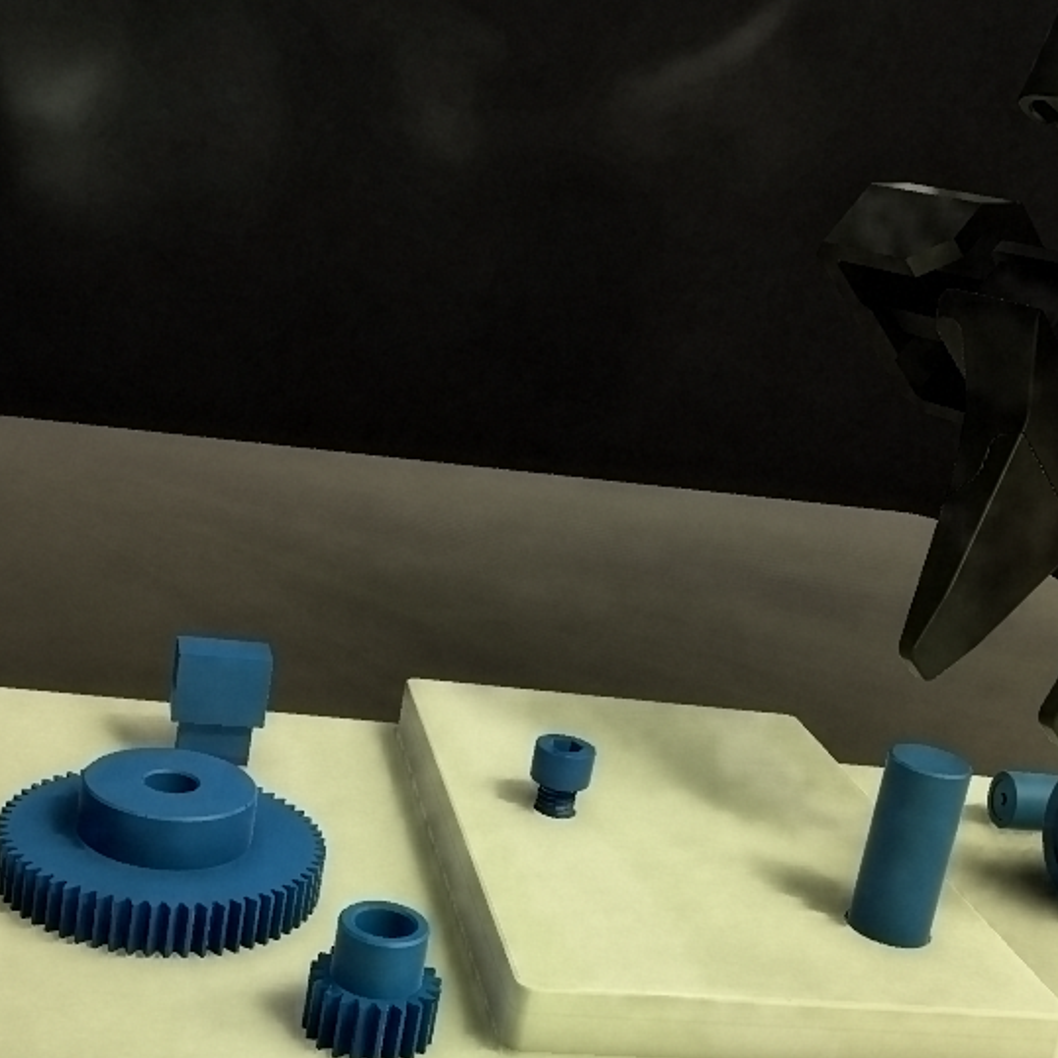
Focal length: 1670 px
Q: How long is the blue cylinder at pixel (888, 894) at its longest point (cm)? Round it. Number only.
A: 4
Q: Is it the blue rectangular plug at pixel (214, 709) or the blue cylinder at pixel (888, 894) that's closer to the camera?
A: blue cylinder
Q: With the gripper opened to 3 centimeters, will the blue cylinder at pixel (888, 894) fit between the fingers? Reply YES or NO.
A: YES
